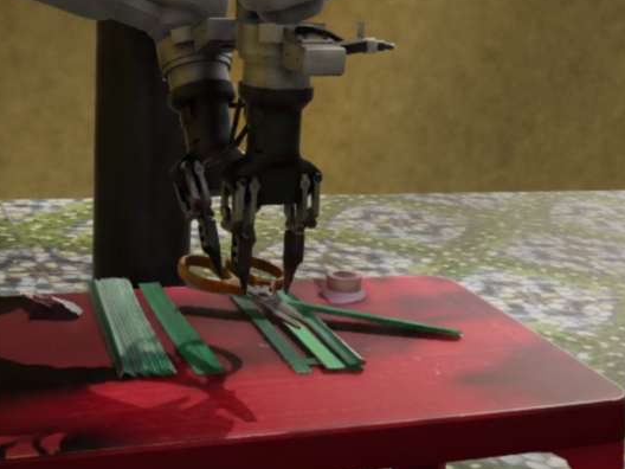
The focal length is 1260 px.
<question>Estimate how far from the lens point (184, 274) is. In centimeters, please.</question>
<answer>123 cm</answer>
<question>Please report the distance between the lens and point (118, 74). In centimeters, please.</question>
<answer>156 cm</answer>
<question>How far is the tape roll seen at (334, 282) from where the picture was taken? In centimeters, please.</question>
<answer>145 cm</answer>
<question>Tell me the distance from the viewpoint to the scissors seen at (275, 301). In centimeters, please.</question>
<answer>118 cm</answer>
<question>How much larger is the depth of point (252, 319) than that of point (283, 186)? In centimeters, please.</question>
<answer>19 cm</answer>
